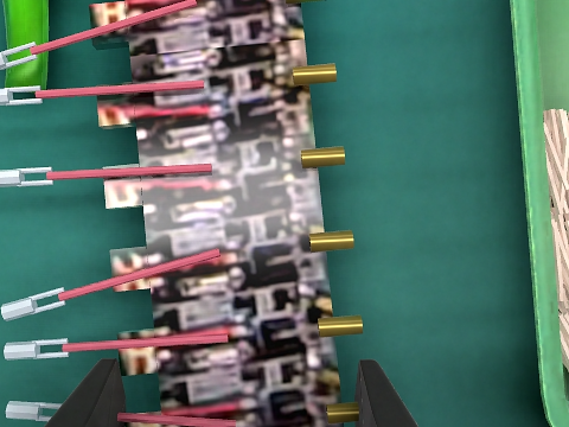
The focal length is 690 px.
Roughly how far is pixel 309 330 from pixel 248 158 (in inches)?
1.37

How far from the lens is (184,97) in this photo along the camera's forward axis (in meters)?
0.13

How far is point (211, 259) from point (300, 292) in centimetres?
1.8

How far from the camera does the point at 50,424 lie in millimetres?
105

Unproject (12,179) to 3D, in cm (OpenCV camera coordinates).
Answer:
(-5.0, -0.6, 12.7)

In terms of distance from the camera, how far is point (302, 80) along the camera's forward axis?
131 mm

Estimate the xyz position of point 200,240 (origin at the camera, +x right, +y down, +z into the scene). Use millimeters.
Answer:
(-16, 5, 132)

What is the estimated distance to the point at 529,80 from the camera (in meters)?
0.13

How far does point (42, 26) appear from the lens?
150 millimetres

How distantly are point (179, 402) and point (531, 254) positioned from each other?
72mm

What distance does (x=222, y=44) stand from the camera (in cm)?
13.4

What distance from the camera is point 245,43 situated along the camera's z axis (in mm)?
134

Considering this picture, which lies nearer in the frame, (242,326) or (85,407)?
(85,407)

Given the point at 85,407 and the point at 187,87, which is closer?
the point at 85,407

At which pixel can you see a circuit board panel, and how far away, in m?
[240, 222], 0.132 m

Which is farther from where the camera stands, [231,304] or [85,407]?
[231,304]

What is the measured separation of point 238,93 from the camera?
0.13 metres
